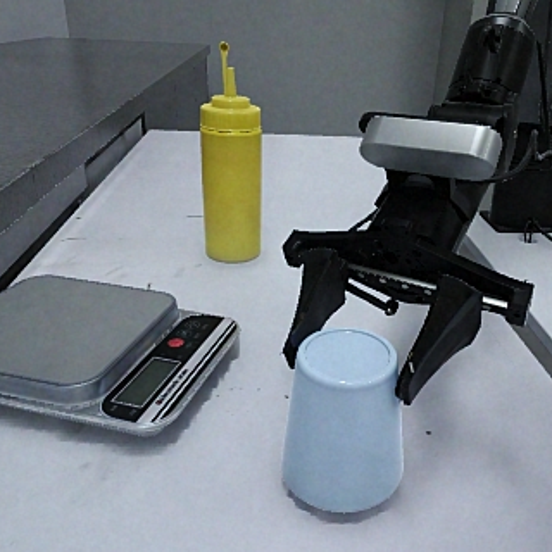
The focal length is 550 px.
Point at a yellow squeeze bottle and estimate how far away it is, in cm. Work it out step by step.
Location: (238, 240)
Edges: (231, 133), (231, 263)
Size in pixels = 263 - 133 = 130 px
Real size ≈ 14.2 cm
Depth = focal length * real size / size in pixels = 550 * 14.2 / 130 = 60.1 cm
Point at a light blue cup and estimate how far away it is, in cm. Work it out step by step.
Location: (340, 466)
Edges: (342, 327), (342, 512)
Size in pixels = 512 - 327 = 185 px
Real size ≈ 10.2 cm
Depth = focal length * real size / size in pixels = 550 * 10.2 / 185 = 30.3 cm
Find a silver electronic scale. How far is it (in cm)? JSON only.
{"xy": [30, 352], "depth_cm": 37.6}
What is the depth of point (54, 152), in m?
0.638
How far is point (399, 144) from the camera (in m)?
0.298
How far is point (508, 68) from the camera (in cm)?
41.8
